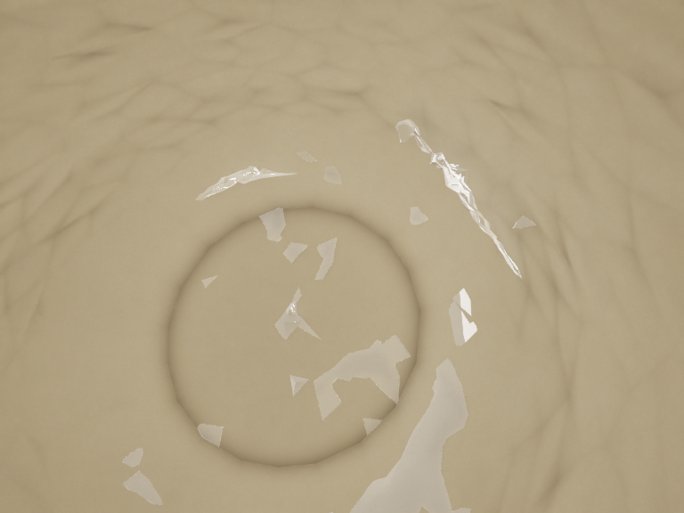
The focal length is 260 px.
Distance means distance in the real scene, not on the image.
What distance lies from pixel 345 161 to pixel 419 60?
0.203 feet

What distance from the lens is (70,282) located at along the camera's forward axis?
0.12m

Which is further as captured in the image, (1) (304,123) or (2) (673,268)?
(1) (304,123)

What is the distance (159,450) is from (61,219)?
109 mm

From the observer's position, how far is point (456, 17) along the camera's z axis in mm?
85

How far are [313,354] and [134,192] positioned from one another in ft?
0.41

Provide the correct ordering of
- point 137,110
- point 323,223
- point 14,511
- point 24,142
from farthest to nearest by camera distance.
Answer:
point 323,223 → point 137,110 → point 24,142 → point 14,511

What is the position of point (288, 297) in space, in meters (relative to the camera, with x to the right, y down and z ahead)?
(-0.031, 0.024, 0.150)

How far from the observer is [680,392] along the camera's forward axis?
4.8 centimetres

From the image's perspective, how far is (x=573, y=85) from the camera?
0.228 feet

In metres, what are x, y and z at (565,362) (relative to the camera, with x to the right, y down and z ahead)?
(0.065, 0.031, 0.077)

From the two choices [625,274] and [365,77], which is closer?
[625,274]

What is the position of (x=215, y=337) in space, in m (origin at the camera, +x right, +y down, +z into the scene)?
(-0.069, 0.044, 0.143)

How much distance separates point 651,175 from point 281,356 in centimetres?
14.5

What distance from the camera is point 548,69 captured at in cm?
7.3

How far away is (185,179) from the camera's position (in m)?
0.15

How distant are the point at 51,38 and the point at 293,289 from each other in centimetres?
13.4

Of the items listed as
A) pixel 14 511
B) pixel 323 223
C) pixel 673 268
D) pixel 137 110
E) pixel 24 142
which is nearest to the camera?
pixel 673 268

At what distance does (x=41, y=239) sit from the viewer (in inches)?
4.37

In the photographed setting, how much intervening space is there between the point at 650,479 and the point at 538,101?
9.3 centimetres

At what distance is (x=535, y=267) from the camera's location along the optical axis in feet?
0.30

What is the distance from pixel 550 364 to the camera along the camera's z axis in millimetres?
81
